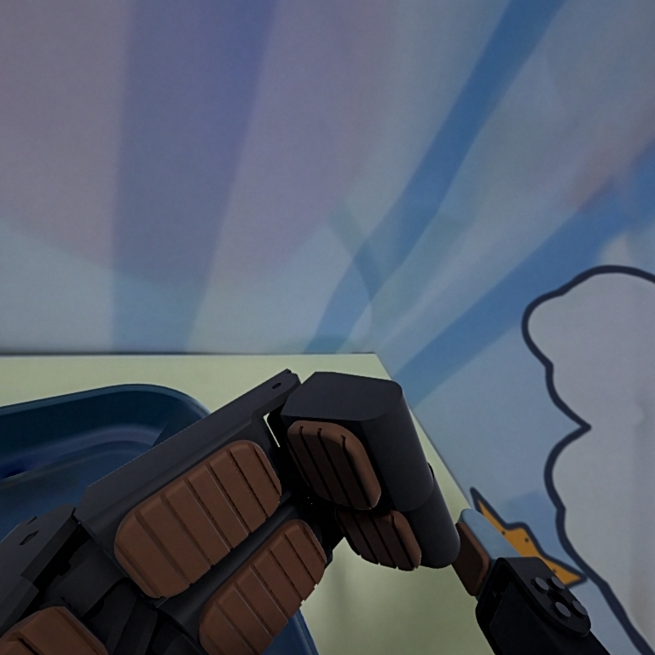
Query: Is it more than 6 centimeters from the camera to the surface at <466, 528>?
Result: yes
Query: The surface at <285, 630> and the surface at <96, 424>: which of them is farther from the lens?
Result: surface at <96, 424>
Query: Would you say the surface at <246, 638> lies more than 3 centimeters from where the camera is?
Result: yes
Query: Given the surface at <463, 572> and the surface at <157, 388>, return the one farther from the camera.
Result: surface at <157, 388>
